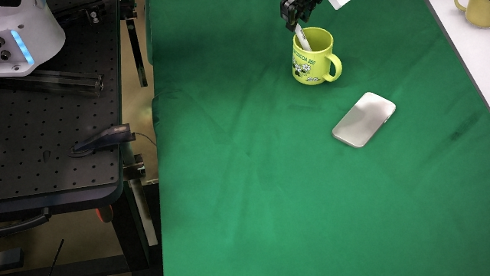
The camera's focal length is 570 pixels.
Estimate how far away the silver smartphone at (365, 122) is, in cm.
123.8
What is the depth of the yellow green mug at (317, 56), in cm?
123.0
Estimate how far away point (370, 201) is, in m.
1.057
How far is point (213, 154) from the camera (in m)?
1.142
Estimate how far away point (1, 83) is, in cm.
106.9
